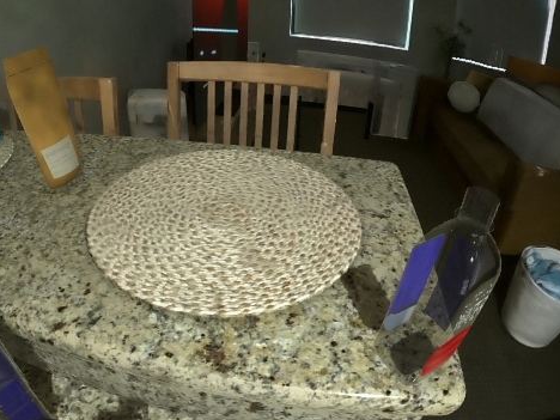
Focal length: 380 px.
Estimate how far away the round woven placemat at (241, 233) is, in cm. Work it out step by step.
Real size ≈ 36.0 cm
Edges: (85, 233), (361, 233)
Apparent size = 361 - 85 = 276 px
Distance = focal length * real size / apparent size = 380 * 36.0 / 276 = 49.6 cm
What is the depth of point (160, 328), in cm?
34.5
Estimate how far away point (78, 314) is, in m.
0.355
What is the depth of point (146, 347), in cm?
32.4
